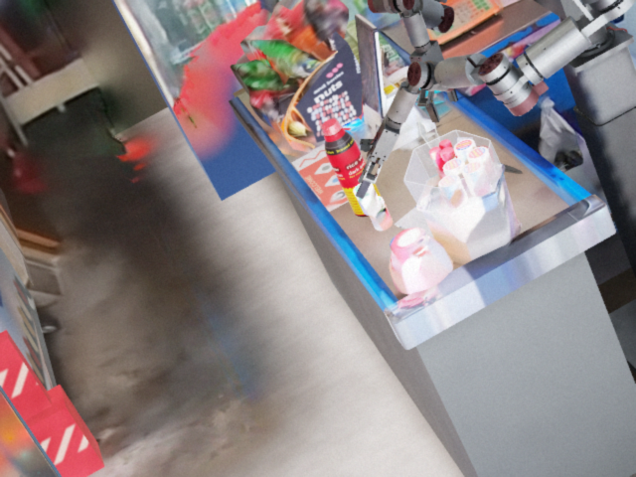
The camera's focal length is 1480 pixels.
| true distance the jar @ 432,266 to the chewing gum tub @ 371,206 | 0.30 metres |
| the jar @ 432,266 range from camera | 3.47 metres |
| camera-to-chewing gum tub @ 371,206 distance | 3.70 metres |
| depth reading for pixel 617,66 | 3.72 metres |
